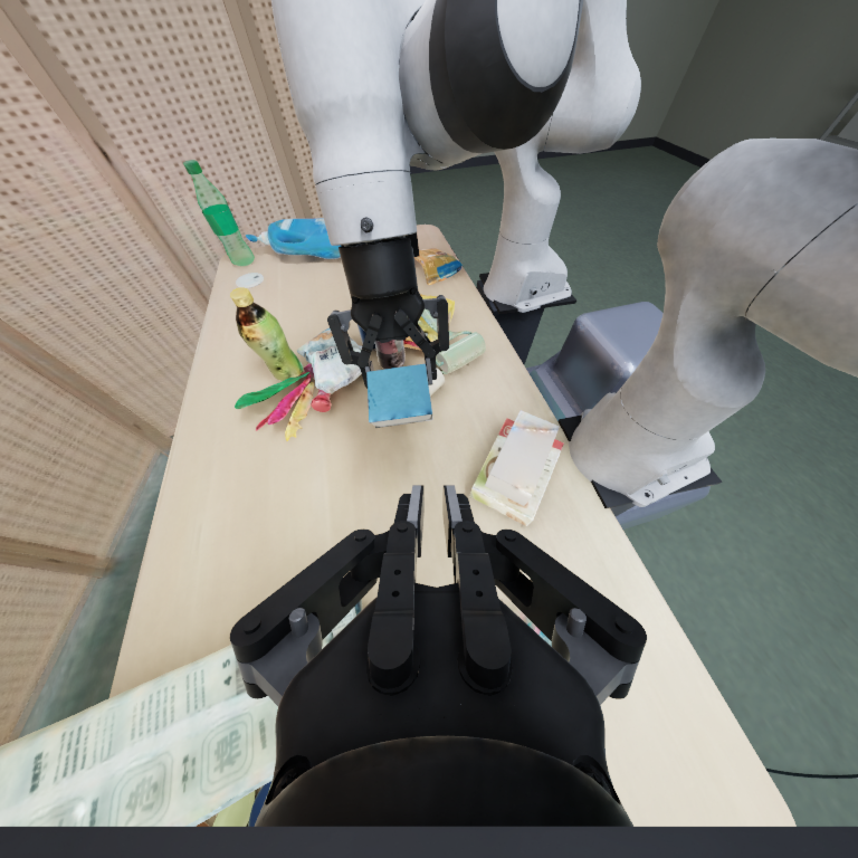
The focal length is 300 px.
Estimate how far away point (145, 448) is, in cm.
125.1
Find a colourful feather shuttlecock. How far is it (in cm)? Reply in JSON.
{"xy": [307, 397], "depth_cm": 58.6}
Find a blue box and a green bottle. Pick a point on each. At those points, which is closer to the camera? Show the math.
Blue box: pixel (388, 396), depth ≈ 32.6 cm
Green bottle: pixel (269, 333), depth ≈ 51.8 cm
Depths: 32.6 < 51.8
Answer: blue box
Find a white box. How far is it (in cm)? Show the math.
Location: (525, 449)
Opposite edges: (505, 497), (538, 417)
Size in pixels = sqrt((538 - 505)^2 + (497 - 417)^2) = 87 px
Physical size ≈ 13.3 cm
Distance from the camera = focal length * physical size / size in pixels = 300 * 13.3 / 87 = 45.9 cm
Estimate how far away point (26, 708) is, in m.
0.835
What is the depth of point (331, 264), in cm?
86.5
